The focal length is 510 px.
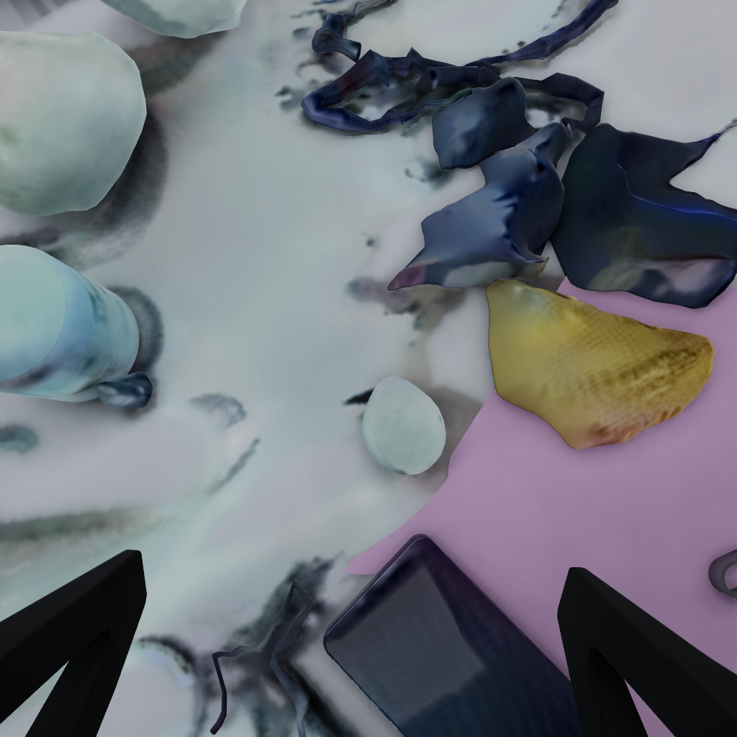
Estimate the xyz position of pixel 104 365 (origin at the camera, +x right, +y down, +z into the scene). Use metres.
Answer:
(-0.142, -0.002, 0.272)

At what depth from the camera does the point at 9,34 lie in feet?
0.82

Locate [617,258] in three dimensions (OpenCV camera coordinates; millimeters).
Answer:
(140, -62, 286)

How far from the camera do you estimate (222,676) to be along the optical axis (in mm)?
275

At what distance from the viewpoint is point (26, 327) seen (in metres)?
0.23

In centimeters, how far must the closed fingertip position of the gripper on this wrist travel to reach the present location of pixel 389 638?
19.2

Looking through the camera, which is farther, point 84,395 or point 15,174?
point 84,395

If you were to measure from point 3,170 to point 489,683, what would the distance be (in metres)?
0.36

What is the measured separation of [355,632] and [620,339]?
0.703 ft

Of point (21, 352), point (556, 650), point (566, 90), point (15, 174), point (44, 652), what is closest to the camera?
point (44, 652)

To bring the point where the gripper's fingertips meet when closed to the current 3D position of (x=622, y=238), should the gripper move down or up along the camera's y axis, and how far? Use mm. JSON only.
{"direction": "up", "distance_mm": 117}

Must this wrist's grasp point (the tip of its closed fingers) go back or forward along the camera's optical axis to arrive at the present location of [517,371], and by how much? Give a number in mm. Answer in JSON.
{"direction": "forward", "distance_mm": 172}

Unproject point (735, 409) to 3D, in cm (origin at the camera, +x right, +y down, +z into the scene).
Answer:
(21.8, 2.5, 30.1)

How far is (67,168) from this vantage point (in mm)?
265

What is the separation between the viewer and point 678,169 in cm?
31.9

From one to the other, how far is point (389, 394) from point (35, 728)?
207 millimetres

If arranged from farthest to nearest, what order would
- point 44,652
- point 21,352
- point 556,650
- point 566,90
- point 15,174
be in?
point 566,90, point 556,650, point 15,174, point 21,352, point 44,652

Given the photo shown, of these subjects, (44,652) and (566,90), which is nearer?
(44,652)

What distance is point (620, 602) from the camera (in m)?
0.09

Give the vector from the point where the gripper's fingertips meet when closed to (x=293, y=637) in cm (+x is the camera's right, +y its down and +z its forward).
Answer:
(-3.8, 10.1, 16.8)

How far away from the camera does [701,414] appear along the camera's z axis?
11.83 inches

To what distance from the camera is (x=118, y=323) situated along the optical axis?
0.913 ft

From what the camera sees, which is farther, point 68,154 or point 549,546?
point 549,546

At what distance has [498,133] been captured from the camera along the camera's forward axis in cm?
31.5

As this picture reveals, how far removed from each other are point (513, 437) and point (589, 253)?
0.12m

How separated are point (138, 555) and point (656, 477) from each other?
0.29 m

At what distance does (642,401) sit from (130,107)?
1.080 ft
